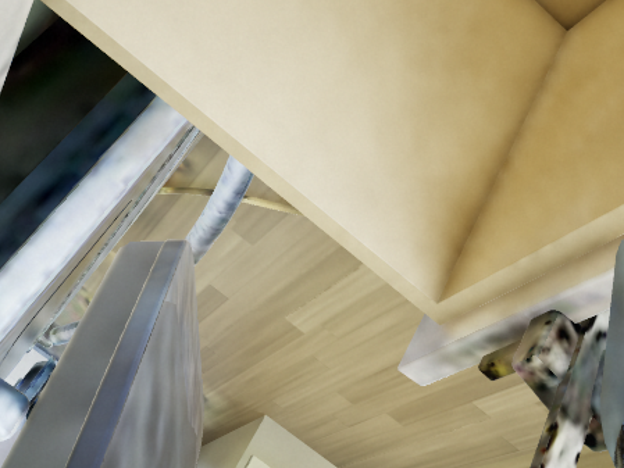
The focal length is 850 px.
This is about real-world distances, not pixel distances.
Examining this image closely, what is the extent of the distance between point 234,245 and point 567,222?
4.743ft

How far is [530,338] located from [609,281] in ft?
0.137

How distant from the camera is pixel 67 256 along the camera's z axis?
0.422 meters

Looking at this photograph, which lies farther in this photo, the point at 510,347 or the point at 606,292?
the point at 510,347

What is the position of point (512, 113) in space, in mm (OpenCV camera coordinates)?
(115, -69, 488)

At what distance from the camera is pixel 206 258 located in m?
1.852

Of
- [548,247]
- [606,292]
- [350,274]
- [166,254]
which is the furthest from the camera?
[350,274]

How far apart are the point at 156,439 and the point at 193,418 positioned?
0.017m

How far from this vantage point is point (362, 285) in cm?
166.3

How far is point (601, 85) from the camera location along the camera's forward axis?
423mm

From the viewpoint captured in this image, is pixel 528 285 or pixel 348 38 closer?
pixel 528 285

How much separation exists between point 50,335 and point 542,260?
89.0 centimetres

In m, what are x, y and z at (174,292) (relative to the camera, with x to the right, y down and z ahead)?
(-0.011, 0.005, 0.069)

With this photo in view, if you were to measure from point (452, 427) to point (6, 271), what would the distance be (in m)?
1.615

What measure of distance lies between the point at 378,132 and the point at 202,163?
1.210 meters

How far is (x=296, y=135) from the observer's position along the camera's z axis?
1.329 feet

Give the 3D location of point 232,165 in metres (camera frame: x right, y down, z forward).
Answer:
(-0.063, -0.054, 0.683)

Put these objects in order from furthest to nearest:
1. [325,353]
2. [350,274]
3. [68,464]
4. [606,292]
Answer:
[325,353] → [350,274] → [606,292] → [68,464]

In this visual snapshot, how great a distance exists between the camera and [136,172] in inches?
18.04

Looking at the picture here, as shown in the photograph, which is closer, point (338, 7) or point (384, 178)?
point (384, 178)

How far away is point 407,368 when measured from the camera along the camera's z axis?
0.424m

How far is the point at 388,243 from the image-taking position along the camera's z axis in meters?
0.406

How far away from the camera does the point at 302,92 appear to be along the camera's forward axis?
41.7 cm
